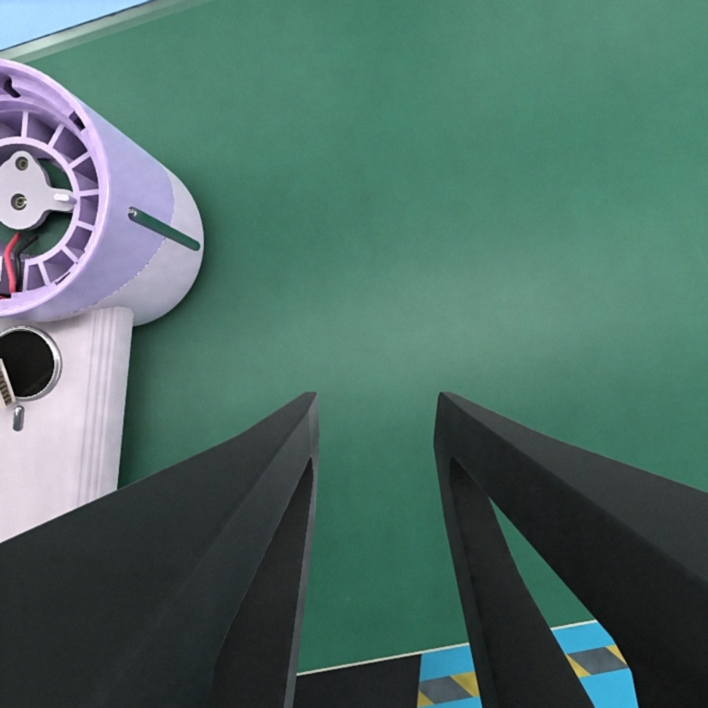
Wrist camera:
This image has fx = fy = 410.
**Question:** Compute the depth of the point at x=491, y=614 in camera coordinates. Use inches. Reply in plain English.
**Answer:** From the viewpoint of this photo, the point at x=491, y=614 is 2.4in away.

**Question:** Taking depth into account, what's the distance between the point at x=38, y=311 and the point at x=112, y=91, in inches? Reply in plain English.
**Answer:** The 3D distance between the point at x=38, y=311 and the point at x=112, y=91 comes to 4.6in.

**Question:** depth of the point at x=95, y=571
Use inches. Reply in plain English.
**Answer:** Seen from the camera, the point at x=95, y=571 lies at a depth of 1.0in.

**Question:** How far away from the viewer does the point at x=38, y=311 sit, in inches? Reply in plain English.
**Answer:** The camera sees the point at x=38, y=311 at a depth of 4.1in.

